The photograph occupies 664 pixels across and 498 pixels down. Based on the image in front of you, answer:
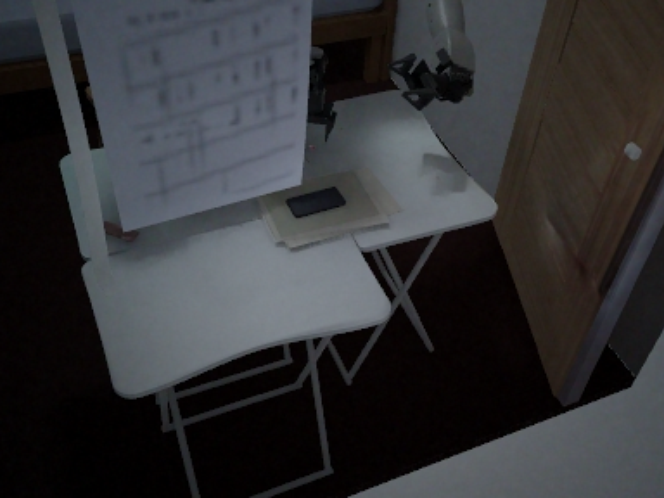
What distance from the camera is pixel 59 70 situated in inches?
35.96

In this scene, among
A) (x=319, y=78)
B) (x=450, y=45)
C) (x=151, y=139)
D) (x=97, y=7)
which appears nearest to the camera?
(x=97, y=7)

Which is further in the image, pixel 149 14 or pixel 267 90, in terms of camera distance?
pixel 267 90

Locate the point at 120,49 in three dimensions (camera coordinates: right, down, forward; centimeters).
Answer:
(-26.0, -24.6, 92.4)

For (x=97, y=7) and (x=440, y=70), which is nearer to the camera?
(x=97, y=7)

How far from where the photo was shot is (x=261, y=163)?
3.777ft

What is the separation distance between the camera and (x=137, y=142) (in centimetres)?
102.9

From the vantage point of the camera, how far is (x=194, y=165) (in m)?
1.097

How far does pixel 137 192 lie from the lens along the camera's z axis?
109.1 centimetres

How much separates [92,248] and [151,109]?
25.0 centimetres

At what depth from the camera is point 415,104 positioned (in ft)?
6.026

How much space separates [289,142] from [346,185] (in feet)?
2.421

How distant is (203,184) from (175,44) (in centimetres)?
24.5

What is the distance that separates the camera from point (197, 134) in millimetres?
1058

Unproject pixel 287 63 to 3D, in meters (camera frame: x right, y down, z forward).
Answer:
(-0.061, -0.258, 1.031)

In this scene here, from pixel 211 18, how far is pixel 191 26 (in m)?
0.028

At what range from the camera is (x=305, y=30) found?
3.293 feet
